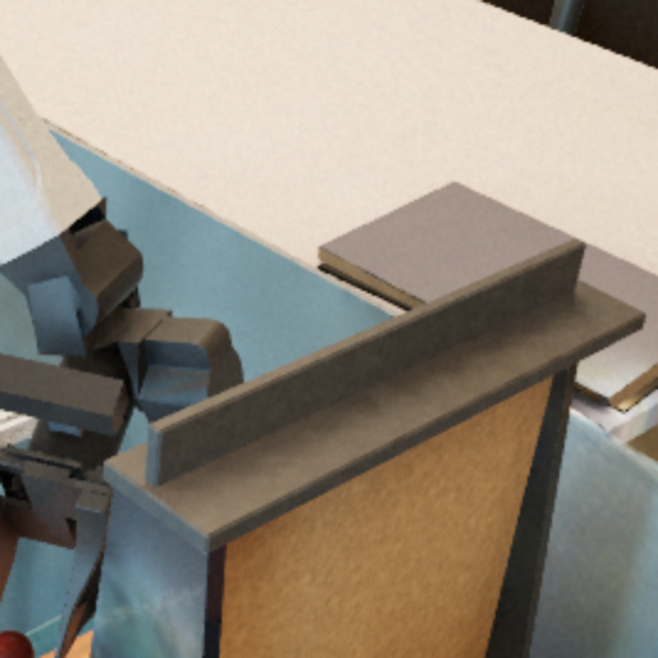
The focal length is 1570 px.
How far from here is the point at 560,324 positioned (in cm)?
91.1

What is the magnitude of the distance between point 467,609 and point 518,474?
0.10 meters

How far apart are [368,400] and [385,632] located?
21.1 centimetres

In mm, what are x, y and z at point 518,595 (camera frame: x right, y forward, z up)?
(127, 1056, -178)

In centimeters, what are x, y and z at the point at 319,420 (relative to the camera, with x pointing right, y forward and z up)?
(-0.5, 79.3, -4.6)

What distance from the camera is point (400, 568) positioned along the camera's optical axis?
94.0 centimetres

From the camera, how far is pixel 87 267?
0.98 m

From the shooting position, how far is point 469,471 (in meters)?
0.95

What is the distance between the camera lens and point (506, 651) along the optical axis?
108.1 centimetres

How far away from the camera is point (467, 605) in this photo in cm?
103.5

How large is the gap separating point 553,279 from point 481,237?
0.51m

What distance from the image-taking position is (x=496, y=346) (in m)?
0.88

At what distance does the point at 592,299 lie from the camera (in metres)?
0.94

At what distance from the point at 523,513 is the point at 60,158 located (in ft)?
1.23

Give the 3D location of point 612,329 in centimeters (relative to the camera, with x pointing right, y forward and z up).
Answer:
(16.1, 91.4, -0.1)

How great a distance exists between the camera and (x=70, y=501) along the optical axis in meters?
0.96
